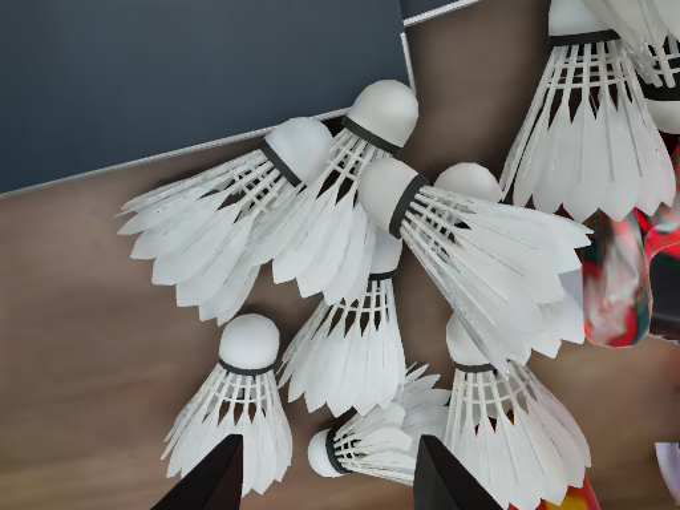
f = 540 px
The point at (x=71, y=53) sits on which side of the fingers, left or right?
From what I can see, left.
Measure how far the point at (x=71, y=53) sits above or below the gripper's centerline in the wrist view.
Approximately 7.5 cm up.
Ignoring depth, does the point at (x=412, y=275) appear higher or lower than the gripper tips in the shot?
In the shot, the point at (x=412, y=275) appears higher than the gripper tips.
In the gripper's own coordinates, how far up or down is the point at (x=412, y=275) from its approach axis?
The gripper's vertical error to the point at (x=412, y=275), expressed in its own frame, is 1.9 cm down.
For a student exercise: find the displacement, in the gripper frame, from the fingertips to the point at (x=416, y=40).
That's 2.7 cm to the right, 7.9 cm up and 11.6 cm forward.
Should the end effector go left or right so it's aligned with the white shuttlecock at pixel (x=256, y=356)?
Should be left.
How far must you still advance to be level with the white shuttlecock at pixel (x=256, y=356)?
About 11.0 cm along the axis.
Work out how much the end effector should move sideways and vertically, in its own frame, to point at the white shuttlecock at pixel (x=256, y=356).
In gripper coordinates, pointing the fingers straight at the white shuttlecock at pixel (x=256, y=356) calls for a shift of 3.6 cm to the left and 4.9 cm down.
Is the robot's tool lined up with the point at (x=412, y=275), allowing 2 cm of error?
nope
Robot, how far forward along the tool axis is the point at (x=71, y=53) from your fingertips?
The point at (x=71, y=53) is 10.6 cm ahead.
